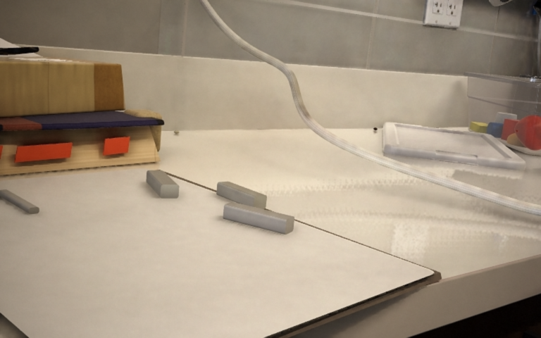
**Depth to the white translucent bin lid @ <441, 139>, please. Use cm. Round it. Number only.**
115

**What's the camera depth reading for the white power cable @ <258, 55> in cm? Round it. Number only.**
87

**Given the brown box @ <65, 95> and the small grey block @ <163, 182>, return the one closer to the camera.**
small grey block

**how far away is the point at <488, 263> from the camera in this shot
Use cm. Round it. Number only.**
50

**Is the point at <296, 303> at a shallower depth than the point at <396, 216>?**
Yes.

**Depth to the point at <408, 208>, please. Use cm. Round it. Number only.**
66

